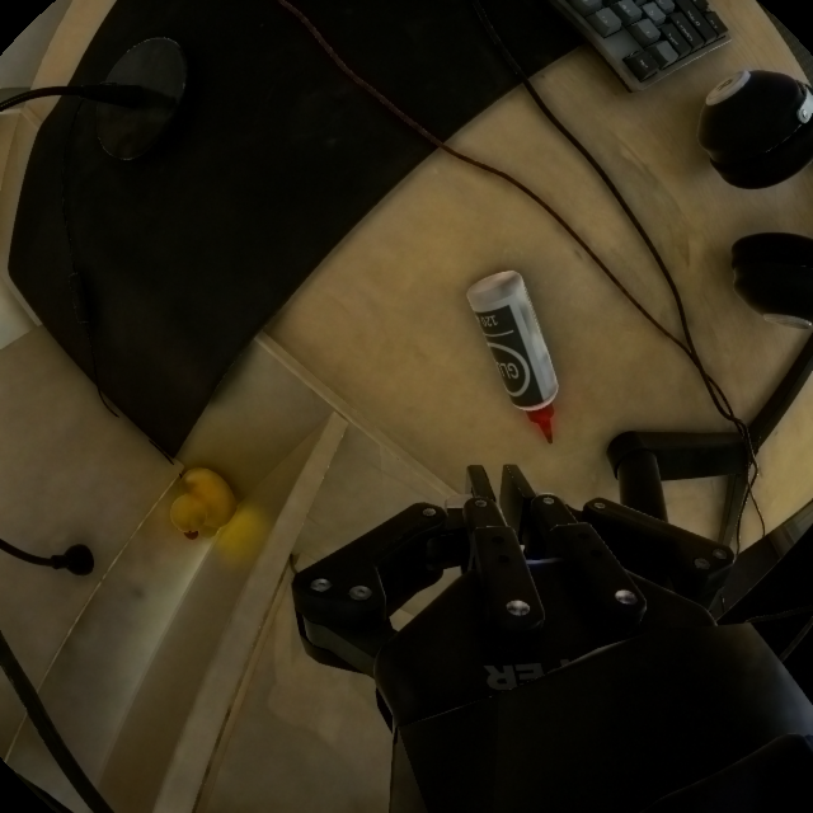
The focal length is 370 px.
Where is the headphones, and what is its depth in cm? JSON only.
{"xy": [737, 160], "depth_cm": 12.6}
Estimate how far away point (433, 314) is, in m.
0.284
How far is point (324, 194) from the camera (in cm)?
24.0
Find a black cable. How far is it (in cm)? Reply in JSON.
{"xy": [698, 363], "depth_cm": 24.9}
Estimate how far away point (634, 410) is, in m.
0.301
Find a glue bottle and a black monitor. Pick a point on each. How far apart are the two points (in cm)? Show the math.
Glue bottle: pixel (518, 322), depth ≈ 23.7 cm
Black monitor: pixel (690, 450), depth ≈ 28.4 cm
Offset across the image ≈ 22.3 cm
Depth offset = 28.4 - 23.7 = 4.7 cm
Total distance = √(offset across the image² + depth offset²) = √(22.3² + 4.7²) = 22.8 cm
